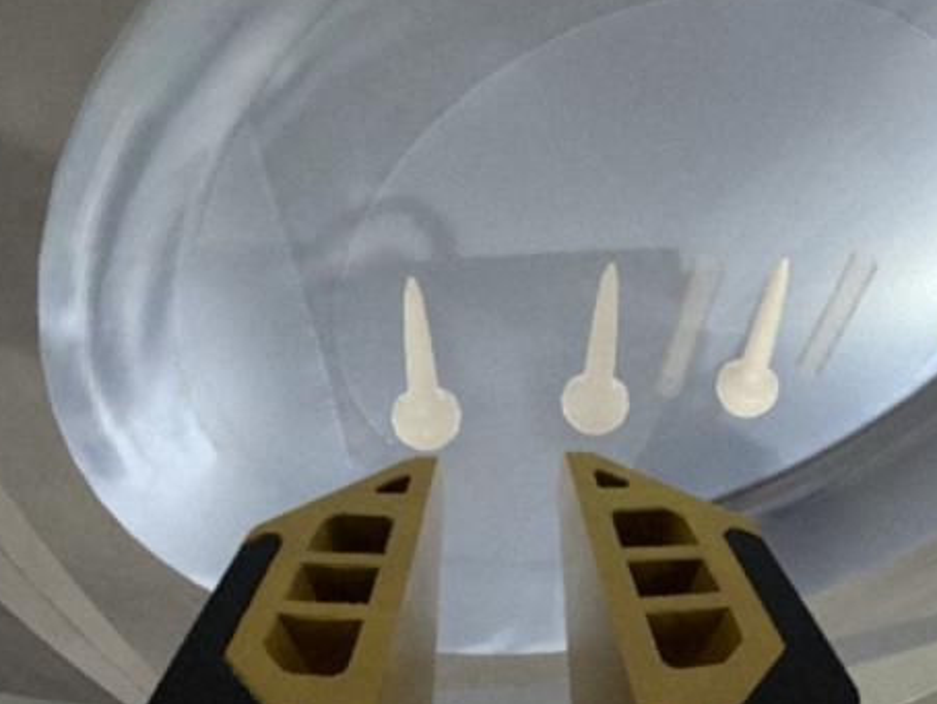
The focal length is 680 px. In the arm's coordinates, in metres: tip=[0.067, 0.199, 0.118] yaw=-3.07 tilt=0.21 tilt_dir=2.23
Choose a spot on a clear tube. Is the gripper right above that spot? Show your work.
Clear tube: at (836, 325)
Going straight down, the gripper lands at: (482, 325)
Gap right in the picture ≈ 0.084 m
Gap up in the picture ≈ -0.002 m
Picture right, in the arm's axes = (cos(yaw), sin(yaw)) = (cos(-3.07), sin(-3.07)) = (-0.997, -0.072)
Picture up, in the arm's axes = (-sin(yaw), cos(yaw)) = (0.072, -0.997)
Move = gap right × picture right + gap up × picture up = 0.084 × (-0.997, -0.072) + (-0.002) × (0.072, -0.997) = (-0.084, -0.004) m
Target = tip + move = (0.067, 0.199) + (-0.084, -0.004) = (-0.017, 0.195) m
Distance to move = √((-0.084)² + (-0.004)²) = 0.084 m
Lined up (within 0.02 m)? 0.084 ≥ 0.02, so no
